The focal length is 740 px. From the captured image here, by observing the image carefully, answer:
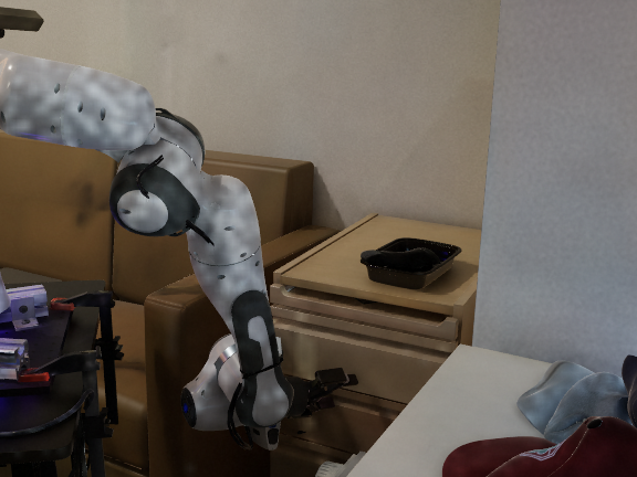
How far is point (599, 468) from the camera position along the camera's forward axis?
62.3 centimetres

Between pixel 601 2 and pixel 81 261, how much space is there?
1.780 metres

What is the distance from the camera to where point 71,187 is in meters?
2.265

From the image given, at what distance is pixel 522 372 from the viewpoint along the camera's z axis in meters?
1.013

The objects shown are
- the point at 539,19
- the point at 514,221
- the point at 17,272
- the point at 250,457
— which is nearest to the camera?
the point at 539,19

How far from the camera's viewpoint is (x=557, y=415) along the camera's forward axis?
84.8 centimetres

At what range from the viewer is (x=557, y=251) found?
3.284 feet

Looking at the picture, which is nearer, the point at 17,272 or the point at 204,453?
the point at 204,453

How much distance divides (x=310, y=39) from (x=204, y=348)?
90.0 centimetres

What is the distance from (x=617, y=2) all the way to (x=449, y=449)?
0.561 meters

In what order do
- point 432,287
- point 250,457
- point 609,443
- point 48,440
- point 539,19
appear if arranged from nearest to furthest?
point 609,443 < point 48,440 < point 539,19 < point 432,287 < point 250,457

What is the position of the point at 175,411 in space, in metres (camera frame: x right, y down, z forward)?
(-0.288, 0.348, 1.491)

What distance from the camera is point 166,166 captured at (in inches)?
39.08

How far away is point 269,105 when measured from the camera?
206.8cm

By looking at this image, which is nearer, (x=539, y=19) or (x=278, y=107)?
(x=539, y=19)

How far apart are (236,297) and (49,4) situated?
1.682 meters

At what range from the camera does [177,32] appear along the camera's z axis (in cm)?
215.4

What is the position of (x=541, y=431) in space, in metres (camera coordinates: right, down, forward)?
(0.256, 0.222, 0.863)

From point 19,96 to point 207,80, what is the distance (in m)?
1.230

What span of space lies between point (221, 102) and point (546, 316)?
1354mm

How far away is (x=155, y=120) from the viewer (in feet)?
3.350

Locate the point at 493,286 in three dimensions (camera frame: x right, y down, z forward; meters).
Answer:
(0.247, 0.068, 1.055)
